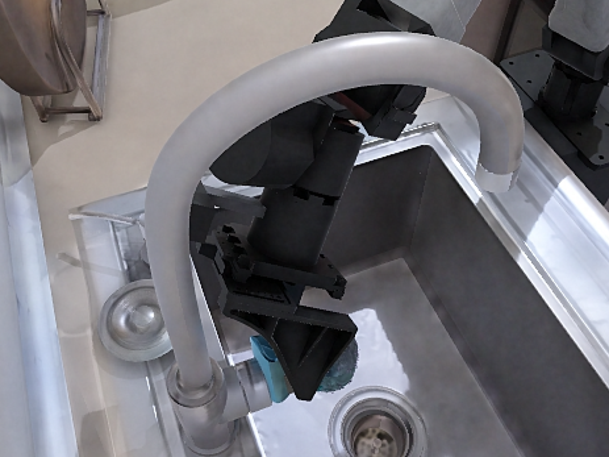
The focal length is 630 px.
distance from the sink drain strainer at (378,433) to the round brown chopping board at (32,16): 0.63 m
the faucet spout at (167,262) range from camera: 0.33 m
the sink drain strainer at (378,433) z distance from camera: 0.82 m
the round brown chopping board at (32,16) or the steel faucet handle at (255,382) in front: the steel faucet handle
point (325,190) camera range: 0.45 m
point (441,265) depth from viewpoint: 0.83 m
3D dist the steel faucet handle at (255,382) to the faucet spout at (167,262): 0.20 m
